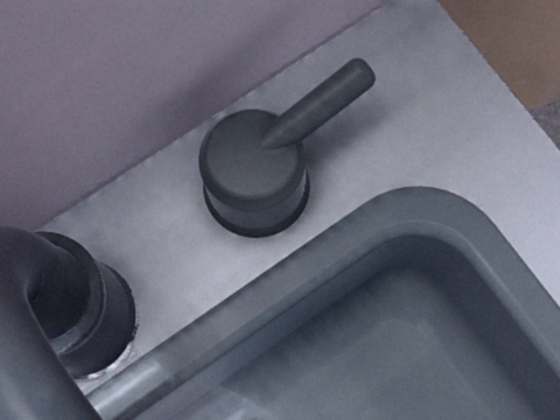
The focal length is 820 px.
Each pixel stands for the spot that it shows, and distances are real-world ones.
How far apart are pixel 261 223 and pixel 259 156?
0.032 metres

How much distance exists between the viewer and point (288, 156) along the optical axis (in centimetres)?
28.1

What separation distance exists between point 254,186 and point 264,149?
0.013 metres

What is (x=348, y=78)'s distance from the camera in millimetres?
276

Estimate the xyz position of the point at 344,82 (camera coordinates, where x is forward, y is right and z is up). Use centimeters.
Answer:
(27.6, 2.2, 4.3)

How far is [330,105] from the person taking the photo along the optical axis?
27.8 centimetres

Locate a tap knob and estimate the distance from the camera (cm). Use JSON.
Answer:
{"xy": [272, 197], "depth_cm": 28.0}

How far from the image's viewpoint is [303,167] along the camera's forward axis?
0.286 meters

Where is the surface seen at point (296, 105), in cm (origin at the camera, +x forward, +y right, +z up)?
(28.1, 0.6, 3.6)

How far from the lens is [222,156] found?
0.281 metres

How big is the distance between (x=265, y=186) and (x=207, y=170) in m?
0.021

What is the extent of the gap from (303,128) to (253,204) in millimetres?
31

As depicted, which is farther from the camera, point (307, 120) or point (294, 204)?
point (294, 204)

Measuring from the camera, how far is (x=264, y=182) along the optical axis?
0.915 ft

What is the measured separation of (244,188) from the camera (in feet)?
0.915

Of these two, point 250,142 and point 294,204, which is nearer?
point 250,142

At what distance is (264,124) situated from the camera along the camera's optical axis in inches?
11.19
